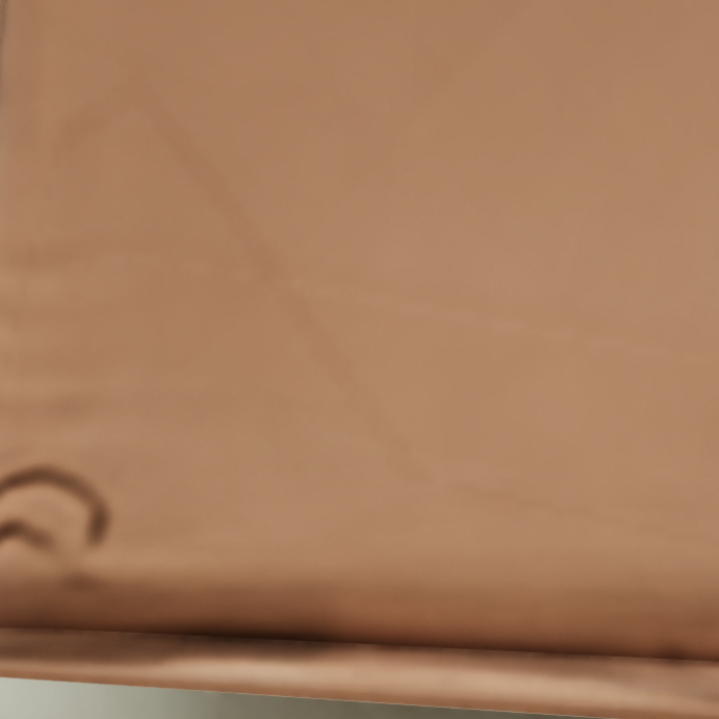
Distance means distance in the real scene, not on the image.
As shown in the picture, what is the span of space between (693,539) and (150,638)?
0.064 metres

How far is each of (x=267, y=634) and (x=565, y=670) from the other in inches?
1.37

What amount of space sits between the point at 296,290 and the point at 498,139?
30 mm

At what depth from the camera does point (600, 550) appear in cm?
9.4

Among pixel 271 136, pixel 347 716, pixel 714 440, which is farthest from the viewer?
pixel 347 716

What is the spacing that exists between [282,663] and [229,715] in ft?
0.377

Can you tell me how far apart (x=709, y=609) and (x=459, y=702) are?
0.027m

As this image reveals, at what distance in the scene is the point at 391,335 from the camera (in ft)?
0.345

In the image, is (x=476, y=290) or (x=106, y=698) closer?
(x=476, y=290)

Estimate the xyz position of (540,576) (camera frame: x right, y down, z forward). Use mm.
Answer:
(19, 23, 95)

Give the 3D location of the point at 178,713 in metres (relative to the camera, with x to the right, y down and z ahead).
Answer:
(-0.042, 0.081, 0.207)

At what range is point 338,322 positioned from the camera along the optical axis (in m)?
0.107

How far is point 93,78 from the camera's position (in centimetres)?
12.5

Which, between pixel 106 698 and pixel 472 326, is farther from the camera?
pixel 106 698

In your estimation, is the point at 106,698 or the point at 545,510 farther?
the point at 106,698

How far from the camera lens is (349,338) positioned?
0.107 m

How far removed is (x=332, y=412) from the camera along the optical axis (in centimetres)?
10.5

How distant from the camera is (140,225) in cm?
11.8

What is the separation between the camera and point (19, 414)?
11.8 centimetres

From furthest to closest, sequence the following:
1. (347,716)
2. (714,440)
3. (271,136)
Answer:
(347,716) → (271,136) → (714,440)

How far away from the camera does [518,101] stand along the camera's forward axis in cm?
10.6

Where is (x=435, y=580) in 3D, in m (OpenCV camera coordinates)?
(0.008, 0.024, 0.099)

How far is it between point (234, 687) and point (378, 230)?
55 millimetres
